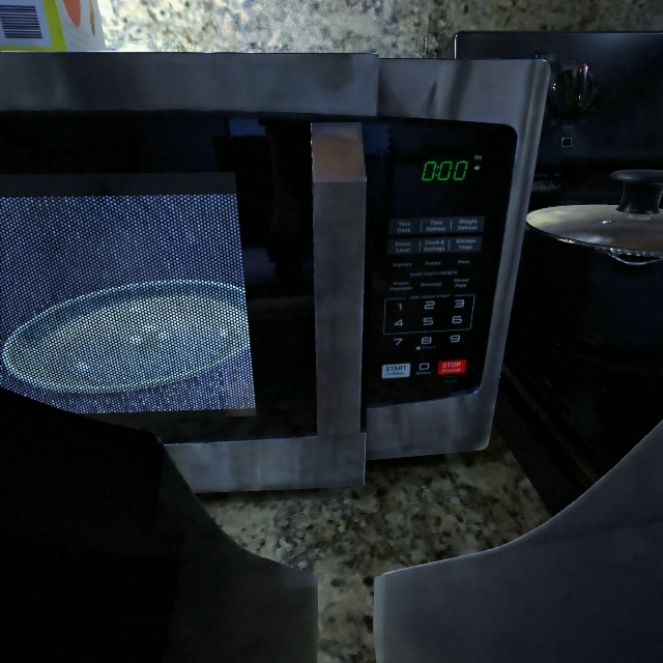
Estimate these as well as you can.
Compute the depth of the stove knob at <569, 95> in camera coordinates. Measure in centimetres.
The depth is 53.0 centimetres.
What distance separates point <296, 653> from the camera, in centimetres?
4.7 centimetres from the camera.
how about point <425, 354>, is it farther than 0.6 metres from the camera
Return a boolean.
false
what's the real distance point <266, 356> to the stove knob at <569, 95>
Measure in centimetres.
Best guess: 49.0 centimetres.
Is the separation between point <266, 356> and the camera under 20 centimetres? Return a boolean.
false
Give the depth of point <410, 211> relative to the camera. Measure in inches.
Around 10.8 inches.
